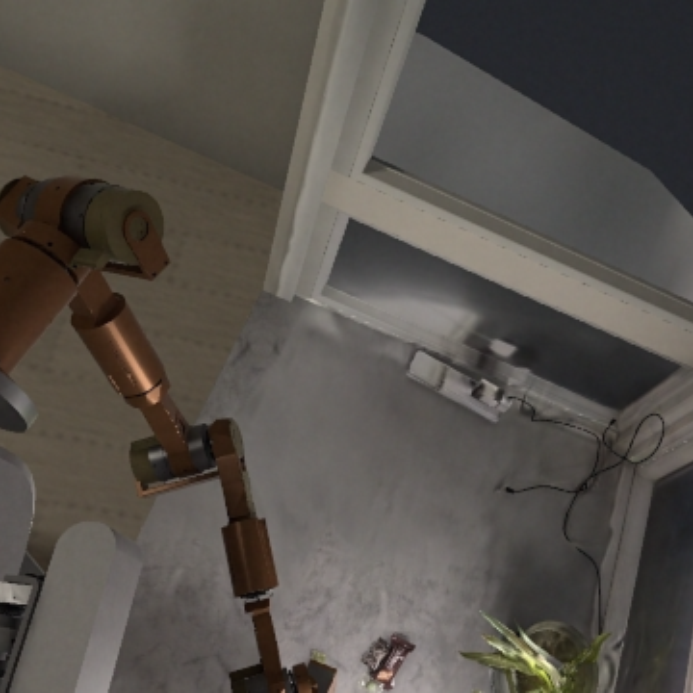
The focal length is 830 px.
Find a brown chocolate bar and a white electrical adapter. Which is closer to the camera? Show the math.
Brown chocolate bar: at (397, 653), depth ~ 142.5 cm
White electrical adapter: at (495, 401), depth ~ 163.0 cm
Compare the depths: 142.5 < 163.0
Answer: brown chocolate bar
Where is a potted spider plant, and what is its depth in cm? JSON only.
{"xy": [514, 665], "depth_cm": 133.6}
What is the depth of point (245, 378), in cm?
157.0
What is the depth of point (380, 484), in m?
1.561
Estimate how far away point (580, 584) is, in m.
1.593
